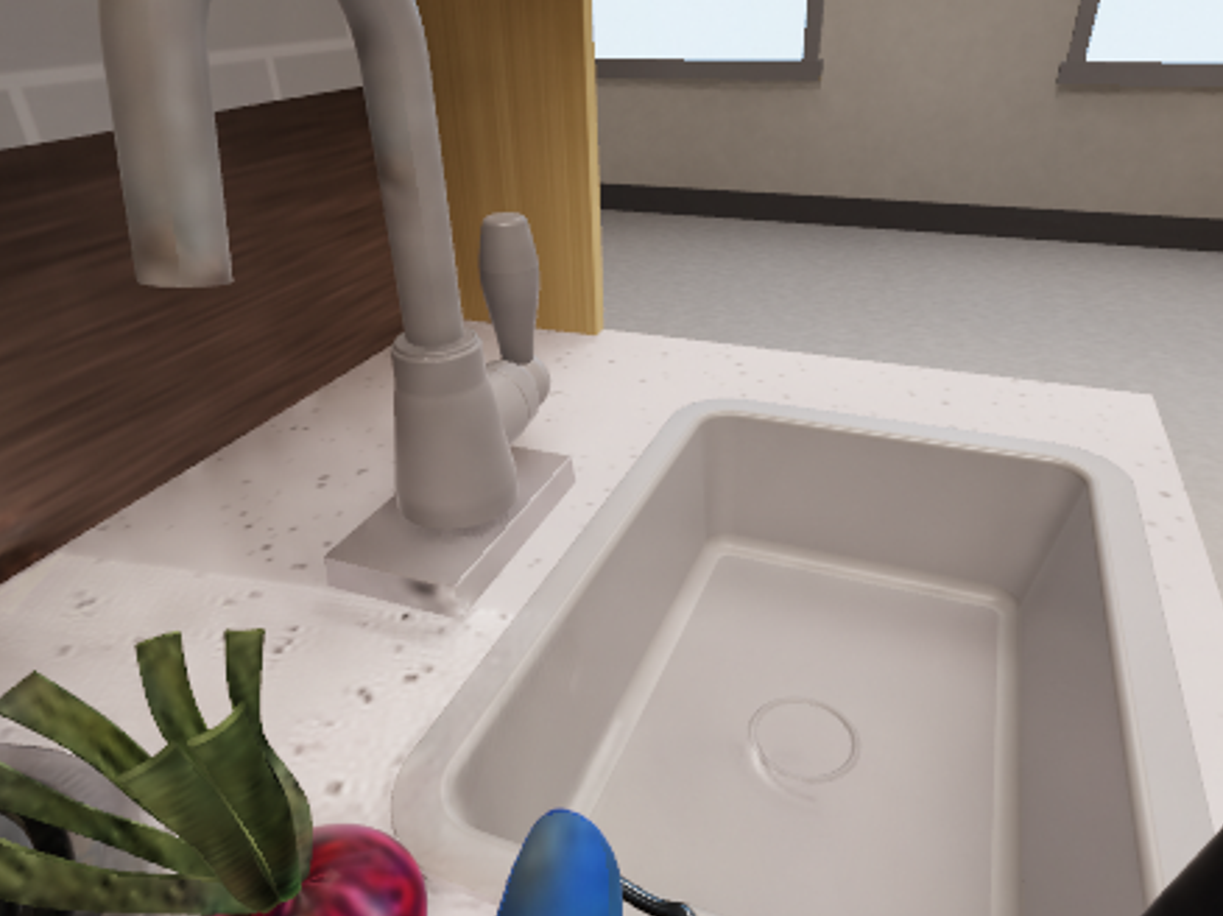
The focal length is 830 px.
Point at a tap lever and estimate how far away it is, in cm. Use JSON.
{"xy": [501, 233], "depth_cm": 28.8}
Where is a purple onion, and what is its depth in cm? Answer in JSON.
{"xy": [224, 786], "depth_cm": 11.6}
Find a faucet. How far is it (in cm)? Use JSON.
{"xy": [185, 205], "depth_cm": 16.7}
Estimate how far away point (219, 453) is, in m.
0.361
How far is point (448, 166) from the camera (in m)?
0.449
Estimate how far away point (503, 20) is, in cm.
40.0
